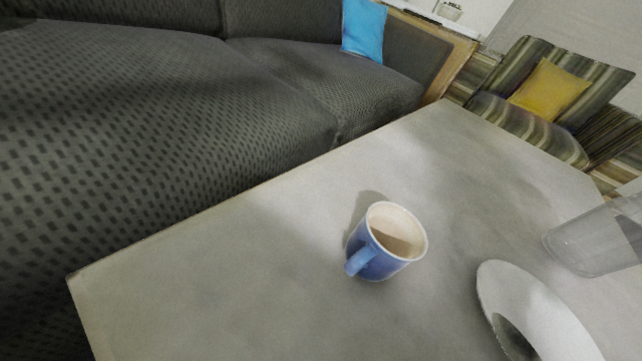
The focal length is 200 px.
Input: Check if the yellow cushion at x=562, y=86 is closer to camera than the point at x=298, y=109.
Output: No.
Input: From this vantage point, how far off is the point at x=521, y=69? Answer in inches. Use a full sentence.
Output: From the lens, the point at x=521, y=69 is about 50.0 inches away.
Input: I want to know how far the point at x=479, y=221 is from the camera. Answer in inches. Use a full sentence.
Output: The distance between the lens and the point at x=479, y=221 is 13.6 inches.
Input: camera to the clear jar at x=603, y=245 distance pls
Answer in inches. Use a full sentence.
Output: The camera is separated from the clear jar at x=603, y=245 by 11.2 inches.
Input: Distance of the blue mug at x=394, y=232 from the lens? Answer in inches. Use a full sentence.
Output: Looking through the camera, the blue mug at x=394, y=232 is about 8.9 inches away.
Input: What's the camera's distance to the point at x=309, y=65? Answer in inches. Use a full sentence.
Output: The point at x=309, y=65 has a depth from the camera of 26.6 inches.
